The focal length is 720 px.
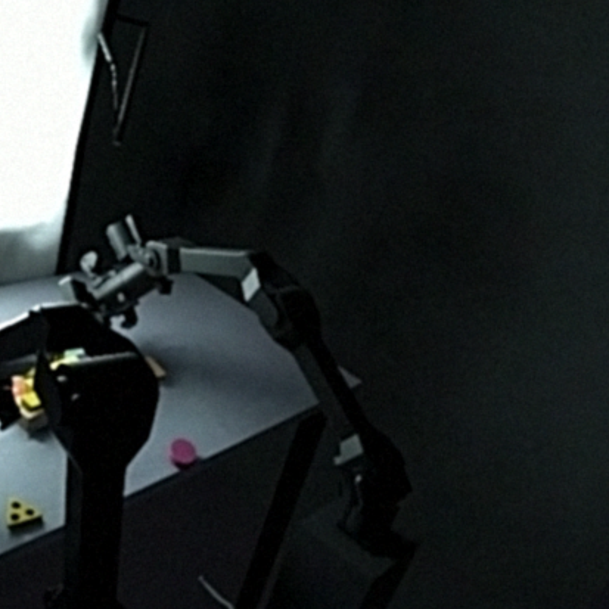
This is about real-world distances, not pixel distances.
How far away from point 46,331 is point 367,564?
2.044 feet

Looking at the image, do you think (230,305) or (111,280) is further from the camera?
(230,305)

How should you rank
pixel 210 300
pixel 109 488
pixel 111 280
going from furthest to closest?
pixel 210 300, pixel 111 280, pixel 109 488

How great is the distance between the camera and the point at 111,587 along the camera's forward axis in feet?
1.909

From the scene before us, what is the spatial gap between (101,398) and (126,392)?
0.068 ft

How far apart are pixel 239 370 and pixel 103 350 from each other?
0.768 metres

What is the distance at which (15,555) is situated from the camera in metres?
0.809

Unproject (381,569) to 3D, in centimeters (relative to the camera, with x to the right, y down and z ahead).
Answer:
(10.6, 37.3, 96.2)

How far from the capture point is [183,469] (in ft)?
3.390

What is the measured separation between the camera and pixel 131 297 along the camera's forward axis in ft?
3.921

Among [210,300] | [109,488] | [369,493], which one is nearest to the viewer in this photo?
[109,488]

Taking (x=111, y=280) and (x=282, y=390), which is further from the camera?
(x=282, y=390)

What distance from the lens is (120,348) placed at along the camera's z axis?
0.568 metres

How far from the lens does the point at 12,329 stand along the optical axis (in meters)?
0.610

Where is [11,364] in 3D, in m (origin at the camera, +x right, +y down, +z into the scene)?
(-0.286, 0.057, 0.660)

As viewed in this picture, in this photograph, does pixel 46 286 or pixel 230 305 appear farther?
pixel 230 305

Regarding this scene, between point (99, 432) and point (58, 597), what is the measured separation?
0.669 ft

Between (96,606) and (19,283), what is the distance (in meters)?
0.945

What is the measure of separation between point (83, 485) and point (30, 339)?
130 mm

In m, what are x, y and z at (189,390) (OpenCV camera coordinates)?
(-0.199, 0.147, 1.230)

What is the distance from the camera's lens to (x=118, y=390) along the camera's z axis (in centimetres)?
50.4

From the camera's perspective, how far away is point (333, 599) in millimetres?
990

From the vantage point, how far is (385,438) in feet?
3.291
